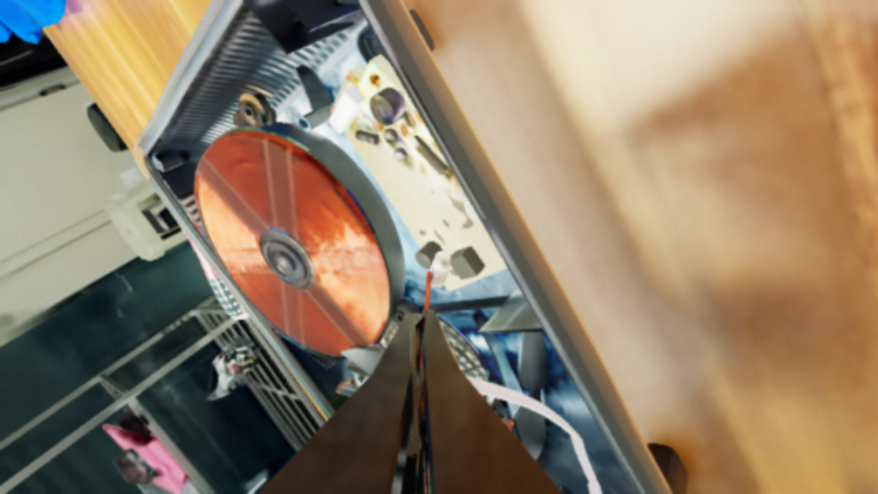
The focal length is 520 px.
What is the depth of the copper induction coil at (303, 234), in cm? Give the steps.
True size ~ 13.6 cm
Opposite edges: (229, 130), (379, 341)
Size in the image = sqrt((379 - 229)**2 + (341 - 130)**2) = 259 px
Distance from the camera = focal length * true size / size in the image = 520 * 13.6 / 259 = 27.3 cm
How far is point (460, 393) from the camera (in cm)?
9.5
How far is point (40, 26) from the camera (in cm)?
43.5
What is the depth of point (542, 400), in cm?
26.0
